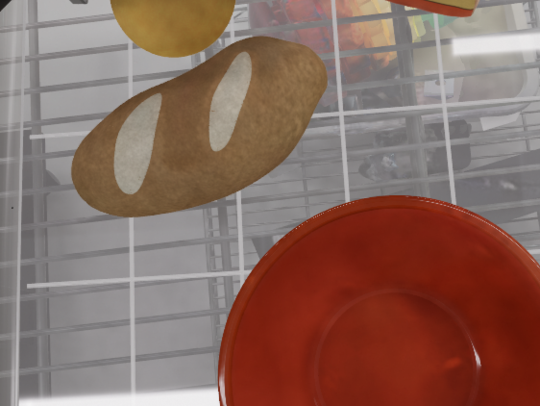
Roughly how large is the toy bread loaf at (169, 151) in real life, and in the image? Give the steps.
Actual size ≈ 13.7 cm
Edge pixels: (80, 199), (326, 69)
Size in the image = √((326 - 80)² + (199 - 69)²) = 278 px
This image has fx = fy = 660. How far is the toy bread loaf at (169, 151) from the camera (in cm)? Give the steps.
Depth = focal length · actual size / size in the image = 660 · 13.7 / 278 = 32.5 cm
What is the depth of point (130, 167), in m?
0.313
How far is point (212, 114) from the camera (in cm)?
31.5
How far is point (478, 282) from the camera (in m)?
0.333
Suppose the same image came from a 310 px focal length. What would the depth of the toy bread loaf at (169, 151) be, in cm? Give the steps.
Depth = focal length · actual size / size in the image = 310 · 13.7 / 278 = 15.3 cm
